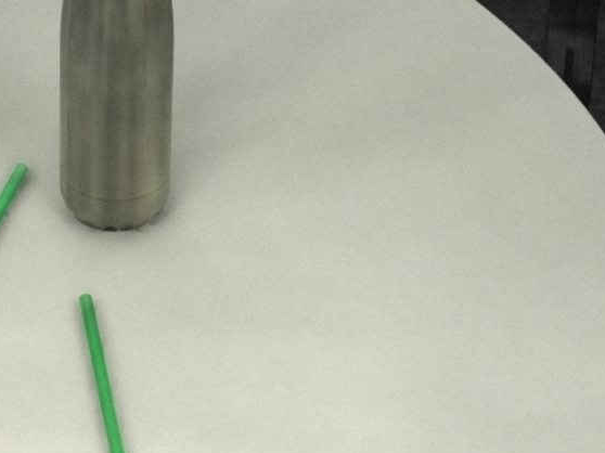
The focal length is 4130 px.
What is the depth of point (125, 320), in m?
2.50
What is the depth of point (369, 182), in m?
2.62
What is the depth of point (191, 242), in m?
2.56
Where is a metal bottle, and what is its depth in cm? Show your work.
Position in the image: (110, 98)
Endpoints: (59, 115), (172, 115)
Apparent size = 172 - 59 = 113 px
Actual size ≈ 6.9 cm
Distance = focal length × actual size / apparent size = 4130 × 6.9 / 113 = 252.2 cm
